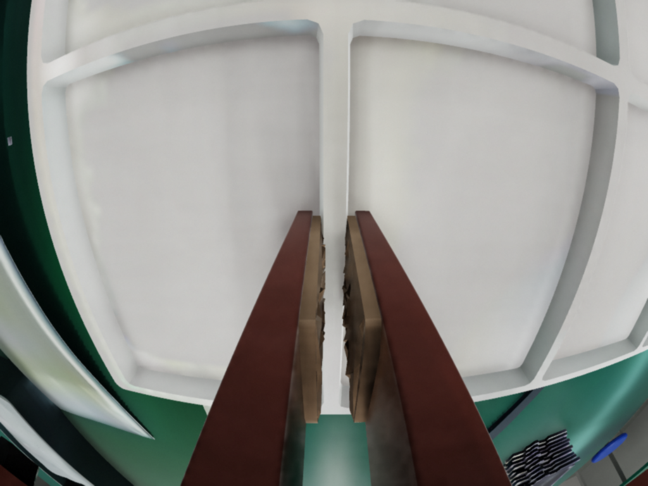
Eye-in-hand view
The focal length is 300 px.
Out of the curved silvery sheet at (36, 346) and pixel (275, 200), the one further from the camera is the curved silvery sheet at (36, 346).
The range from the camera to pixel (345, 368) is 3.6 in.
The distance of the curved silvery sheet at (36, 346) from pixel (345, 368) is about 7.4 in.
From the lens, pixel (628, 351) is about 3.4 in away.
